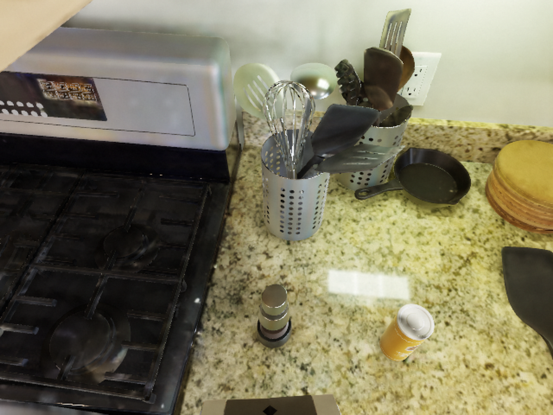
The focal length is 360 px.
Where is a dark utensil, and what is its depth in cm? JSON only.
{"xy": [389, 67], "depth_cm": 55.8}
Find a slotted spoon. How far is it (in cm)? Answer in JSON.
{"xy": [243, 75], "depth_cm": 57.1}
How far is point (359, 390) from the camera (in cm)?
53.3
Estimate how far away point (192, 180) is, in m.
0.772
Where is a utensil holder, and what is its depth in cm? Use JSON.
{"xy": [278, 224], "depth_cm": 65.9}
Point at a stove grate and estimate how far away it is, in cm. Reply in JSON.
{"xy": [146, 394], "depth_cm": 48.6}
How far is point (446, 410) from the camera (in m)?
0.517
